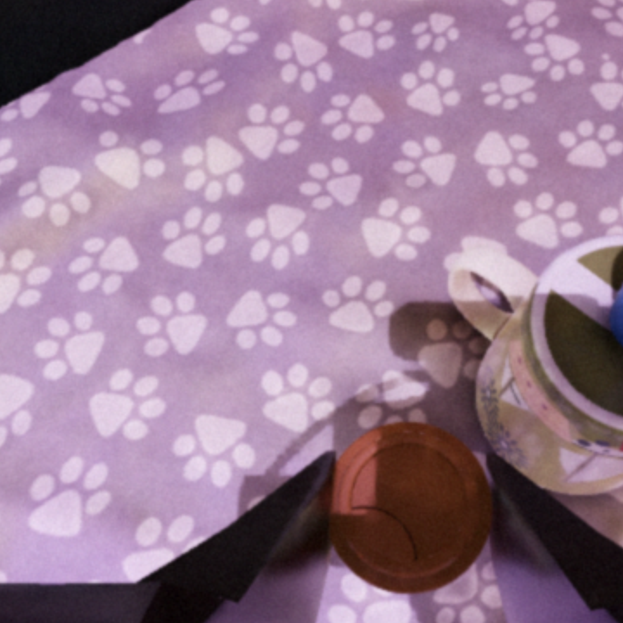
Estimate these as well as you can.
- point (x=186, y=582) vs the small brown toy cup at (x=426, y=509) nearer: point (x=186, y=582)
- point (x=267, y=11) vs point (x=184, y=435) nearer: point (x=184, y=435)
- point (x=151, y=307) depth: 13 inches
